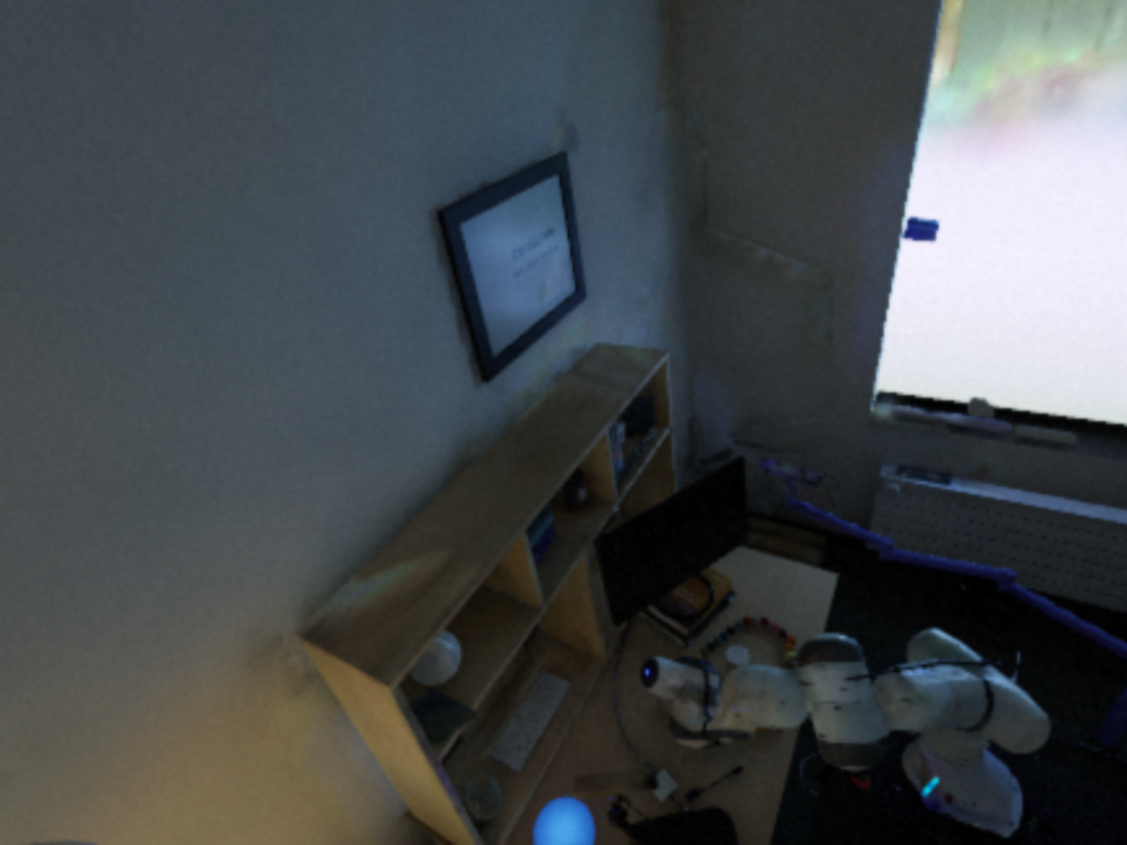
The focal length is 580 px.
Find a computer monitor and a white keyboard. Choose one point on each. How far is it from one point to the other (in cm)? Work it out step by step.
Computer monitor: pixel (704, 527), depth: about 174.1 cm
White keyboard: pixel (511, 741), depth: about 158.7 cm
Difference across the image: about 79.3 cm
Depth difference = 174.1 - 158.7 = 15.4 cm
Straight-line distance = sqrt(difference across the image^2 + depth difference^2) = sqrt(79.3^2 + 15.4^2) = 80.8 cm
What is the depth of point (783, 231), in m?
2.29
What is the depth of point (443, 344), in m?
1.31
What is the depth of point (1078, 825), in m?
1.23
